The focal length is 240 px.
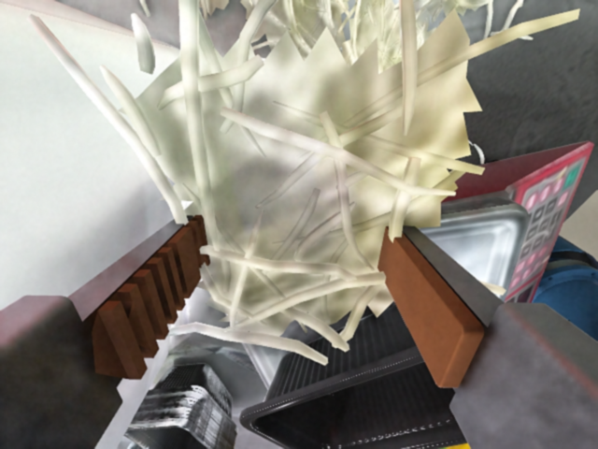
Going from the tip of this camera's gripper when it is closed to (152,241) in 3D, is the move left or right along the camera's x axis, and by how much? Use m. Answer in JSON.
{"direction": "left", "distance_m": 0.031}

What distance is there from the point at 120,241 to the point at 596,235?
1774 millimetres

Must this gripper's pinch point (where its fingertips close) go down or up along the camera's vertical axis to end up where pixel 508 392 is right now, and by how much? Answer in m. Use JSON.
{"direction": "down", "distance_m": 0.017}

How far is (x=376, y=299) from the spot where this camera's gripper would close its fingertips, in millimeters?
33

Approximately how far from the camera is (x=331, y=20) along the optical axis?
17.2 cm

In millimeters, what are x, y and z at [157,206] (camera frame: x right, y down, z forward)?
(-128, -16, 214)

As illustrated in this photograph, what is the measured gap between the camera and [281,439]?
20.3cm

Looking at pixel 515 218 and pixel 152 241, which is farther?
pixel 515 218

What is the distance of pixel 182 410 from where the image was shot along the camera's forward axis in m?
0.348

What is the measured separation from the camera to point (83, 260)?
0.475 feet

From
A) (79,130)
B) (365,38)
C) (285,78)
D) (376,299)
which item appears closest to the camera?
(285,78)

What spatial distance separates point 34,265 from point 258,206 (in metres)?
0.130

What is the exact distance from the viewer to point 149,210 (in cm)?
20.2

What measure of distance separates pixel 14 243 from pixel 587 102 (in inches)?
15.39

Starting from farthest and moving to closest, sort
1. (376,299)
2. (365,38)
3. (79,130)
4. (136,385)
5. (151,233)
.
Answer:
(136,385) → (151,233) → (365,38) → (79,130) → (376,299)

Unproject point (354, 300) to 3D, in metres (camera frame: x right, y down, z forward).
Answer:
(0.018, 0.025, 0.077)

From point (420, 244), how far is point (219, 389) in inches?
20.79

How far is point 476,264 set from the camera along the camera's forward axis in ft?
0.522

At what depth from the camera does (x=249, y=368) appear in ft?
1.438

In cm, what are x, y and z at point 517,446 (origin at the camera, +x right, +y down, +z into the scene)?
(2.6, 2.7, 2.9)

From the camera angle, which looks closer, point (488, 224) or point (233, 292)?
point (233, 292)

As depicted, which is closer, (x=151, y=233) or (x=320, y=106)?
(x=320, y=106)

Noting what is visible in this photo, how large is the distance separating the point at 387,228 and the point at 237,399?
1.963ft

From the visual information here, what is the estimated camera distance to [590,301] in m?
0.354

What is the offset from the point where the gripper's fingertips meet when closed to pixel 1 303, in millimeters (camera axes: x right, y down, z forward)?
(-129, 30, 33)

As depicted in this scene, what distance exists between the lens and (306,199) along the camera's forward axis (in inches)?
2.50

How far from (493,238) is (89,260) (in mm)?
255
